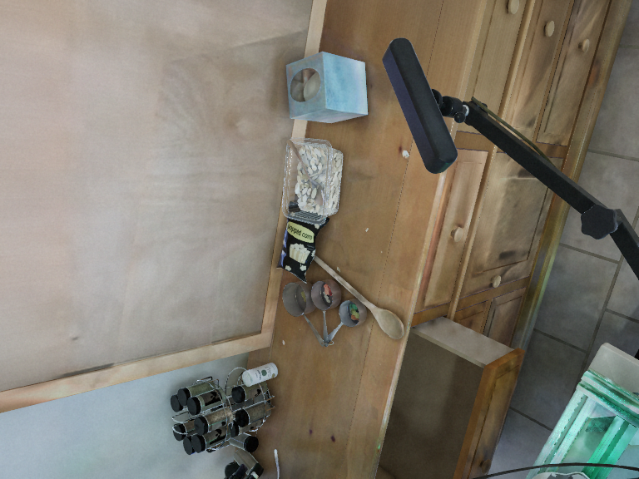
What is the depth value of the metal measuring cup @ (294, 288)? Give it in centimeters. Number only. 131.5
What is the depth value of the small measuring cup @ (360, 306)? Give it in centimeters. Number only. 115.9
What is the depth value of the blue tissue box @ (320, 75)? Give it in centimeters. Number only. 103.8
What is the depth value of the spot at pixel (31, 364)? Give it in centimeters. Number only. 100.1
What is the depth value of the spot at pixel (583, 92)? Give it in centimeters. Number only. 154.3
